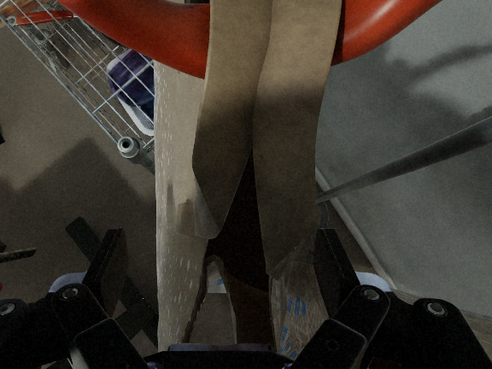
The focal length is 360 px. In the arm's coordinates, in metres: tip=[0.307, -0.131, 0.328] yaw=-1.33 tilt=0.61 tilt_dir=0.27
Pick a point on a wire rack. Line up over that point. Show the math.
Wire rack: at (135, 149)
Where the gripper would land: (227, 233)
Gap right in the image ~ -0.136 m
Gap up in the image ~ 0.123 m
Image right, in the arm's axes = (cos(yaw), sin(yaw)) = (cos(-1.33), sin(-1.33)) = (0.238, -0.971)
Image up, in the arm's axes = (-sin(yaw), cos(yaw)) = (0.971, 0.238)
Move = gap right * image right + gap up * image up = -0.136 * (0.238, -0.971) + 0.123 * (0.971, 0.238) = (0.087, 0.161) m
New position = tip + move = (0.307, -0.131) + (0.087, 0.161) = (0.394, 0.030) m
Distance to move = sqrt(0.087**2 + 0.161**2) = 0.183 m
Lined up already (within 0.02 m)? 0.183 >= 0.02, so no
